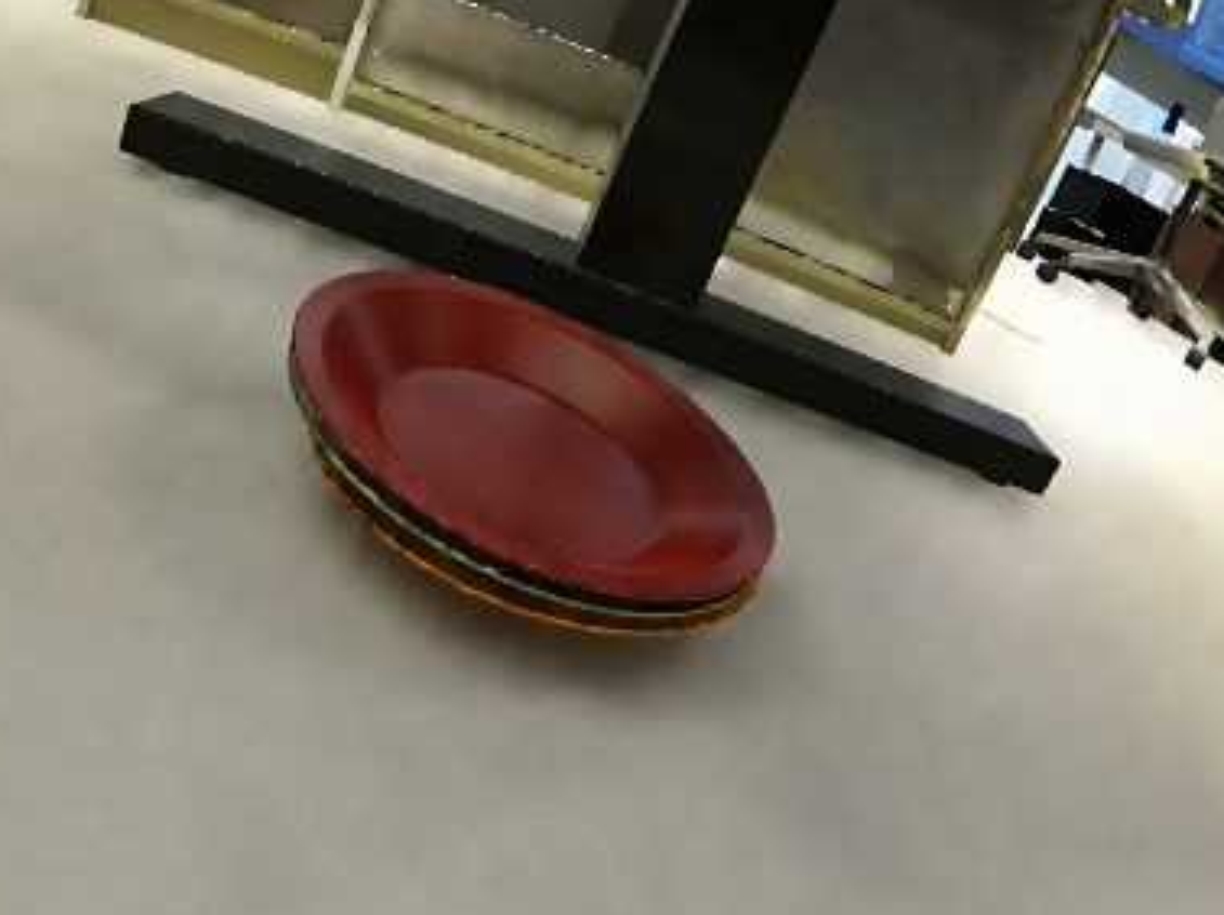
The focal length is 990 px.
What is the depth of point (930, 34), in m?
0.830
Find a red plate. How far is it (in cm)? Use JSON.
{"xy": [530, 436], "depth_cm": 34.6}
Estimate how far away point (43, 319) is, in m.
0.310
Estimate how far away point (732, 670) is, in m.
0.310
